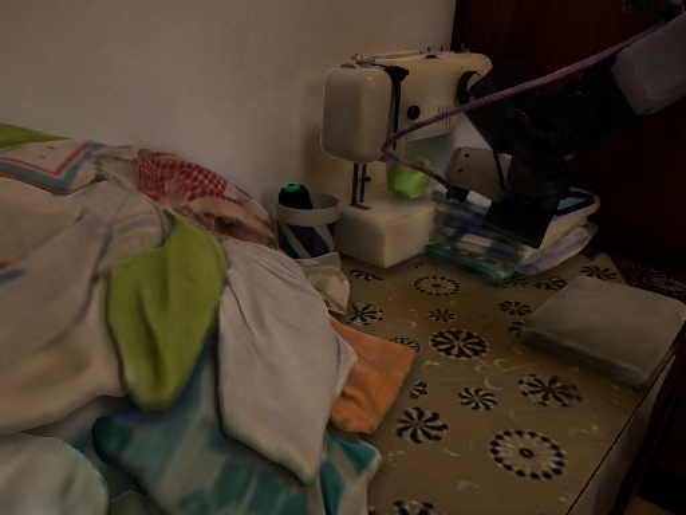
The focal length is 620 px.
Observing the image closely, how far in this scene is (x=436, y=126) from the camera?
97.4 cm

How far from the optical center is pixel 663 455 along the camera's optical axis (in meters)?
1.083

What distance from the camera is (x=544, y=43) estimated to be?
1083 mm

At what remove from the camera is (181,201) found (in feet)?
2.497

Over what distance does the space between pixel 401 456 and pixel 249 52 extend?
0.562 metres

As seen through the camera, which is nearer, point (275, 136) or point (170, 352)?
point (170, 352)

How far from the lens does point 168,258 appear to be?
1.491 feet

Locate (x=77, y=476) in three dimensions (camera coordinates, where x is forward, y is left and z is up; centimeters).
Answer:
(38.5, 16.4, -13.5)

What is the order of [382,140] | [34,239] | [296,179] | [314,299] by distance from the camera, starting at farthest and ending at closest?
[296,179]
[382,140]
[314,299]
[34,239]

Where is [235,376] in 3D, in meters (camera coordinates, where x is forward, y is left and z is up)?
(0.443, 0.077, -0.084)

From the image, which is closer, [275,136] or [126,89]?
[126,89]

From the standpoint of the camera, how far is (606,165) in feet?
3.481

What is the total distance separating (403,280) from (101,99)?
46.3 cm

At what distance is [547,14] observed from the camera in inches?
42.09

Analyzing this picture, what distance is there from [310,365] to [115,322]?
0.184 metres

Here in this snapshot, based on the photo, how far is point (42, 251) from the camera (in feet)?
1.394

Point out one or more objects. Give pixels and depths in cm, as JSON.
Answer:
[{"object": "folded towel", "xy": [606, 337], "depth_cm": 71.5}, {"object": "green towel", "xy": [157, 306], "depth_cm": 43.1}, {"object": "orange cloth", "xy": [367, 408], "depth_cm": 55.3}, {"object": "white towel", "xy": [273, 377], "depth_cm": 48.8}]
